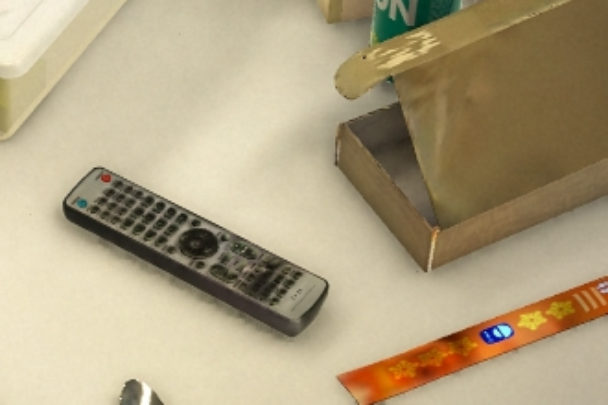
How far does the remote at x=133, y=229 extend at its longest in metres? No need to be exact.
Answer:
0.2 m
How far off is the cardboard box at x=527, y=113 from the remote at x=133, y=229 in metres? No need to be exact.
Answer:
0.3 m
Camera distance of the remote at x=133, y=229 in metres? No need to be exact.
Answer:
2.7 m
